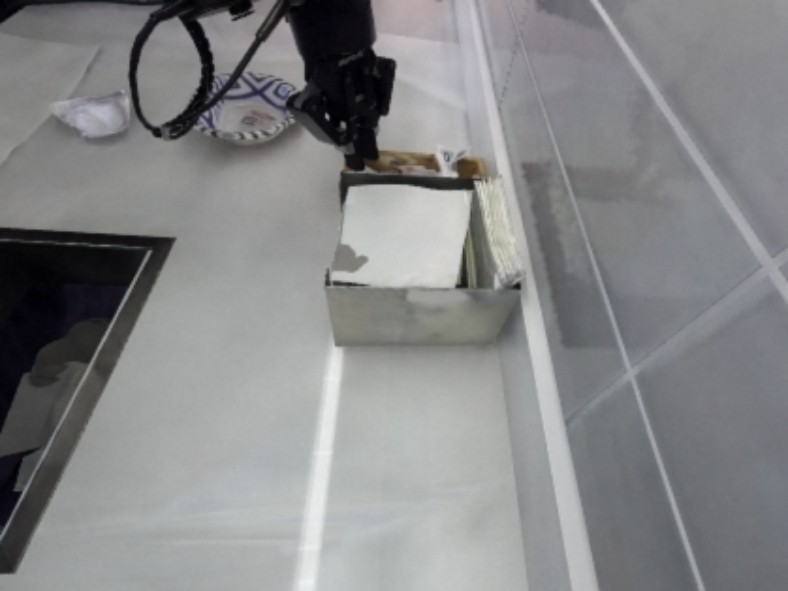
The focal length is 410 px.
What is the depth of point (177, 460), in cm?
32.8
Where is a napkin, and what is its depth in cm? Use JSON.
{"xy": [397, 251], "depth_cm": 36.4}
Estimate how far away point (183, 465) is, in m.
0.326
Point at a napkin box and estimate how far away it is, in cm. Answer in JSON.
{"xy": [410, 309], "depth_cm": 36.3}
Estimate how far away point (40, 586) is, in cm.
27.1
